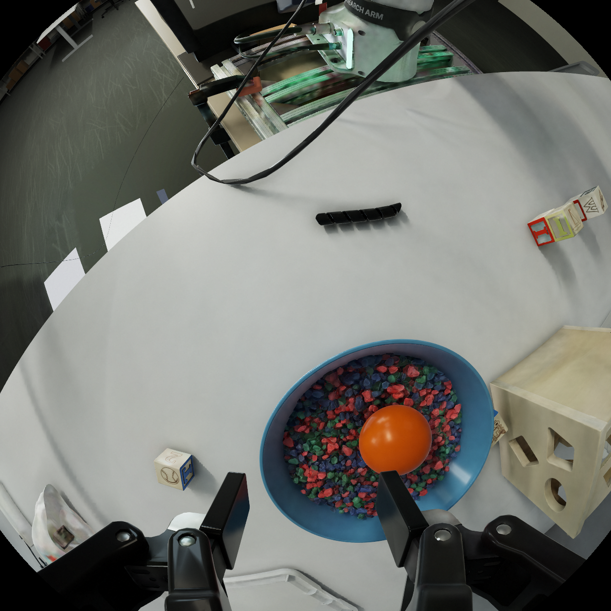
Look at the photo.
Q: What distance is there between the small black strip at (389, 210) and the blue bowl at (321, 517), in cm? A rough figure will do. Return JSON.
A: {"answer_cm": 27}
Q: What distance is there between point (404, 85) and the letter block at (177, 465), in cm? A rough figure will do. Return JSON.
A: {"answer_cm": 61}
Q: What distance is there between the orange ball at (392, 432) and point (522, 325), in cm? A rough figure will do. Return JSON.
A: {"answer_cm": 20}
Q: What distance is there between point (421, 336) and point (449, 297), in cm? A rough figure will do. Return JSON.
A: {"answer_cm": 5}
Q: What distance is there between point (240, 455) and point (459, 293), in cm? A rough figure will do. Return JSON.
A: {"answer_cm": 26}
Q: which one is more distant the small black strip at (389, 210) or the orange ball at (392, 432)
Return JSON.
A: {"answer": "small black strip"}
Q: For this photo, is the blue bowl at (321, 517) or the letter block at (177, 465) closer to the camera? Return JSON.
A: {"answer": "blue bowl"}
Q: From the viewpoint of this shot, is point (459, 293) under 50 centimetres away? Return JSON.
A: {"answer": true}
